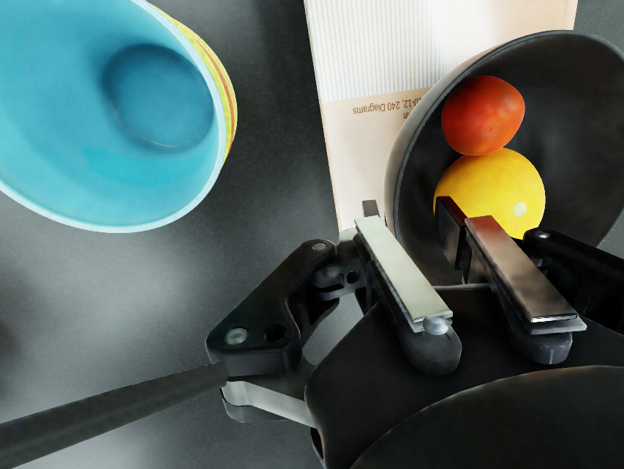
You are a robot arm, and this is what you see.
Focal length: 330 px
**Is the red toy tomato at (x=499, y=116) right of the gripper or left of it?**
Right

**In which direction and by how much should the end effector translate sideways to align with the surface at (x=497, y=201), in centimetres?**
6.4 centimetres to the right

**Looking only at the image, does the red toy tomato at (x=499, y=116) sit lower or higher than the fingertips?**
Higher

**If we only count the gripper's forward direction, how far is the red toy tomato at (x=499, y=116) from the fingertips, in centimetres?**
3.7 centimetres

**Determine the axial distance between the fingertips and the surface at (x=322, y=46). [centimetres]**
7.1 centimetres

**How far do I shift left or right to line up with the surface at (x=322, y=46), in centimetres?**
4.2 centimetres to the left

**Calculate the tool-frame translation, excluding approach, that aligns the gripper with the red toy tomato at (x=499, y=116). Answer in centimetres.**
5.7 centimetres to the right and 4.4 centimetres up

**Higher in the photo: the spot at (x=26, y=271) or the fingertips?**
The fingertips

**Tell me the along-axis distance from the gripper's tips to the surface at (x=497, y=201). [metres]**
0.031 metres

